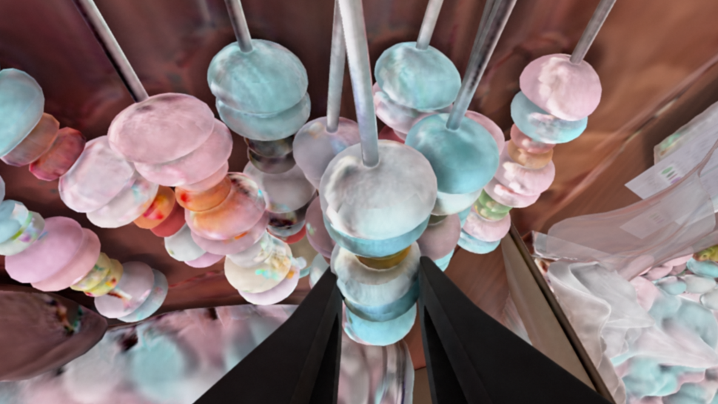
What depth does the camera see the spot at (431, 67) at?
9.9 cm

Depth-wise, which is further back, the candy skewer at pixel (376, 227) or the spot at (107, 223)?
the spot at (107, 223)

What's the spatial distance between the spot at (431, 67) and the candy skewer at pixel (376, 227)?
5.4 cm

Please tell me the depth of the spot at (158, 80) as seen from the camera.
10.7 cm

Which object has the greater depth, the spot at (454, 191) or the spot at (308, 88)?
the spot at (308, 88)

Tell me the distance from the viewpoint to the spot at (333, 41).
8.2 cm

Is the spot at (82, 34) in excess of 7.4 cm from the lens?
yes

